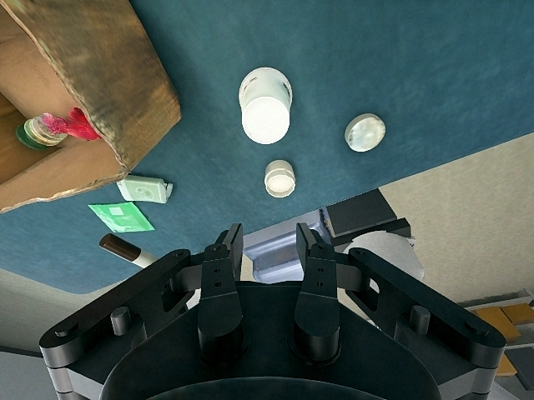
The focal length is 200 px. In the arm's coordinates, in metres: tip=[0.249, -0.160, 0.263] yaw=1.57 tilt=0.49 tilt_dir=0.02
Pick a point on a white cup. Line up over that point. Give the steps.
White cup: at (259, 120)
Going straight down, the gripper lands at: (266, 124)
Gap right in the picture ≈ -0.008 m
Gap up in the picture ≈ 0.037 m
Picture right, in the arm's axes = (cos(yaw), sin(yaw)) = (cos(1.57), sin(1.57)) = (0.001, 1.000)
Picture up, in the arm's axes = (-sin(yaw), cos(yaw)) = (-1.000, 0.001)
Move = gap right × picture right + gap up × picture up = -0.008 × (0.001, 1.000) + 0.037 × (-1.000, 0.001) = (-0.037, -0.008) m
Target = tip + move = (0.249, -0.160) + (-0.037, -0.008) = (0.212, -0.168) m
Length of the move = √((-0.037)² + (-0.008)²) = 0.038 m
Lined up to begin with (within 0.02 m)? 0.038 ≥ 0.02, so no
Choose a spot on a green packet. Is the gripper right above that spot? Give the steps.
Green packet: at (108, 214)
Going straight down, the gripper lands at: (266, 124)
Gap right in the picture ≈ -0.336 m
Gap up in the picture ≈ -0.178 m
Picture right, in the arm's axes = (cos(yaw), sin(yaw)) = (cos(1.57), sin(1.57)) = (0.001, 1.000)
Picture up, in the arm's axes = (-sin(yaw), cos(yaw)) = (-1.000, 0.001)
Move = gap right × picture right + gap up × picture up = -0.336 × (0.001, 1.000) + (-0.178) × (-1.000, 0.001) = (0.178, -0.336) m
Target = tip + move = (0.249, -0.160) + (0.178, -0.336) = (0.427, -0.496) m
Length of the move = √(0.178² + (-0.336)²) = 0.380 m
Lined up (within 0.02 m)? 0.380 ≥ 0.02, so no
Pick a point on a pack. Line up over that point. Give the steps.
Pack: at (150, 187)
Going straight down, the gripper lands at: (266, 124)
Gap right in the picture ≈ -0.210 m
Gap up in the picture ≈ -0.098 m
Picture right, in the arm's axes = (cos(yaw), sin(yaw)) = (cos(1.57), sin(1.57)) = (0.001, 1.000)
Picture up, in the arm's axes = (-sin(yaw), cos(yaw)) = (-1.000, 0.001)
Move = gap right × picture right + gap up × picture up = -0.210 × (0.001, 1.000) + (-0.098) × (-1.000, 0.001) = (0.098, -0.210) m
Target = tip + move = (0.249, -0.160) + (0.098, -0.210) = (0.347, -0.370) m
Length of the move = √(0.098² + (-0.210)²) = 0.232 m
Lined up to begin with (within 0.02 m)? 0.232 ≥ 0.02, so no
